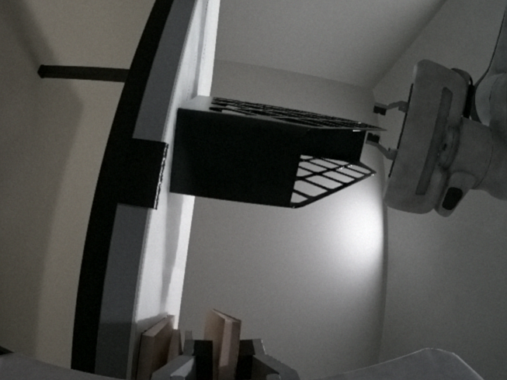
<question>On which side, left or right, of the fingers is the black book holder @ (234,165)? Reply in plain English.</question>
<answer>The black book holder @ (234,165) lies to the gripper's right.</answer>
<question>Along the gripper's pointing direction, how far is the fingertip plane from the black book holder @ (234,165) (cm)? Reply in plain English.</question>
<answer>In the pointing direction, the distance still to close between the jaws and the black book holder @ (234,165) is 9.4 cm.</answer>
